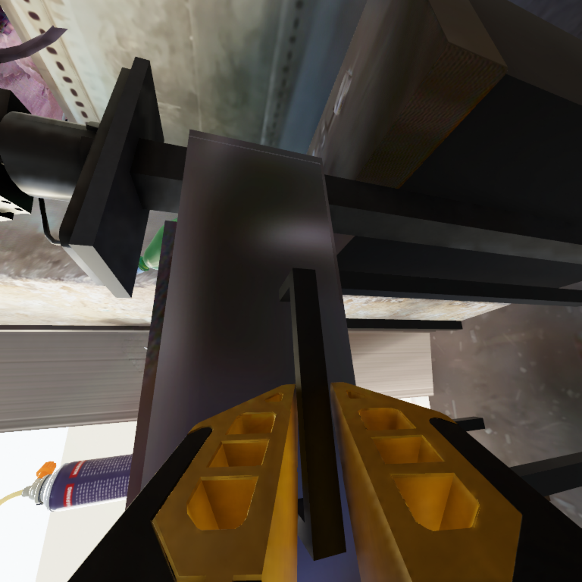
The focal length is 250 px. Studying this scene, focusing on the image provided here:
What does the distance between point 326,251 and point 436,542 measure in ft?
0.395

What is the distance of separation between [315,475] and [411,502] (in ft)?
0.117

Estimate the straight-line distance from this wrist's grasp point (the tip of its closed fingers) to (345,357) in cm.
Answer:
3.3

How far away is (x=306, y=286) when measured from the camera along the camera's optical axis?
100 millimetres

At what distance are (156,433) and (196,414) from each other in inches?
0.55

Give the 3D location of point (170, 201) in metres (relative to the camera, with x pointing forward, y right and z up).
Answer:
(0.227, -0.112, 0.083)

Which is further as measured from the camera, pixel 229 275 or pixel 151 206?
pixel 151 206

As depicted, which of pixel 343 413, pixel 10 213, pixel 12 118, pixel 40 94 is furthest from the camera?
pixel 40 94

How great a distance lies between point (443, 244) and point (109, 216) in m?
0.366

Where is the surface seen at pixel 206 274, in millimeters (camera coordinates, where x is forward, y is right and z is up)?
(115, -39, 8)

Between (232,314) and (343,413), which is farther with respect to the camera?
(232,314)

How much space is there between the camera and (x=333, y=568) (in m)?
0.087

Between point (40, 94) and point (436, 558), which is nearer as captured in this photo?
point (436, 558)

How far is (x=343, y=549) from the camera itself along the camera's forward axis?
2.76 inches

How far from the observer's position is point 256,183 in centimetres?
14.4

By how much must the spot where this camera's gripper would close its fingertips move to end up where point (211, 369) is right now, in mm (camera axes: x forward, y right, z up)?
(8, -41, 7)

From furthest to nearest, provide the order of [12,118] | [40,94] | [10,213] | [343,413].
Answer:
[40,94], [10,213], [12,118], [343,413]

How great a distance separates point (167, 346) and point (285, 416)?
0.193 feet

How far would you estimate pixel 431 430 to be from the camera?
56mm

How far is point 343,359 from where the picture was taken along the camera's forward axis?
0.387 feet

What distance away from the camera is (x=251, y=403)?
0.249 feet

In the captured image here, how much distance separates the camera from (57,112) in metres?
0.485

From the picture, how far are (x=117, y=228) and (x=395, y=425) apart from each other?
0.685 ft

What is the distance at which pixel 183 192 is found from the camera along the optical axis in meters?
0.128

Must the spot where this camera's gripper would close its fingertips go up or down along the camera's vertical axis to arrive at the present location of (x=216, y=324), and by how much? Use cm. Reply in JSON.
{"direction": "up", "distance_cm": 2.4}

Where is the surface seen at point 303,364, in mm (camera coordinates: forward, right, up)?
(87, 4, -26)

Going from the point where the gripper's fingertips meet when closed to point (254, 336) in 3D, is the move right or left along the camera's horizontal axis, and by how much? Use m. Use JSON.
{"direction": "left", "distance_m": 0.024}
